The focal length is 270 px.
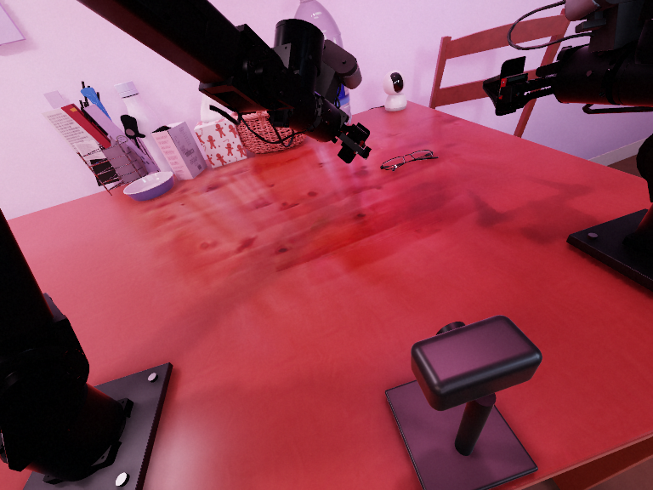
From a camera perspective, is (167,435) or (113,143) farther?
(113,143)

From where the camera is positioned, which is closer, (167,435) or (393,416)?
(393,416)

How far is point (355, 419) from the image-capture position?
0.235 m

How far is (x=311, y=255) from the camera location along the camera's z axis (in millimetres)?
422

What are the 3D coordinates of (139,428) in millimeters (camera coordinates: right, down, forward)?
(-179, 175, 254)

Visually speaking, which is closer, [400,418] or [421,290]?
[400,418]

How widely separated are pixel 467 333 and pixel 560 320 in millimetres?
201

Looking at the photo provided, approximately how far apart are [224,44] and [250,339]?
1.011 ft

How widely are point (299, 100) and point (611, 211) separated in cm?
44.8

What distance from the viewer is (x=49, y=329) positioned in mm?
191

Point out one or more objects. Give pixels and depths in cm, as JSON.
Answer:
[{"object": "wire rack", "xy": [124, 168], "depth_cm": 83.5}, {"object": "gingerbread man tissue box", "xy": [221, 140], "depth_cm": 81.6}, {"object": "round dish", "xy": [144, 186], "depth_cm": 82.4}, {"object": "long blue packet", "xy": [85, 91], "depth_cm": 74.4}, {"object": "glasses", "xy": [396, 162], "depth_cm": 59.7}, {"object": "white carton", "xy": [187, 149], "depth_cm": 79.7}]

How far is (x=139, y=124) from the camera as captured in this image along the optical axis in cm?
78.5

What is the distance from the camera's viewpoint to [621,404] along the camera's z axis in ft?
0.681

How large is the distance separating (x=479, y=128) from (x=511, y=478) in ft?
2.369

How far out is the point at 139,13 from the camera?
7.66 inches

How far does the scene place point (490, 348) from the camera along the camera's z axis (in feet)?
0.448

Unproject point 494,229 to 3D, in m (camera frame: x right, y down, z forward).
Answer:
(0.243, -0.023, 0.386)

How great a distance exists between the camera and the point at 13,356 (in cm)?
17.4
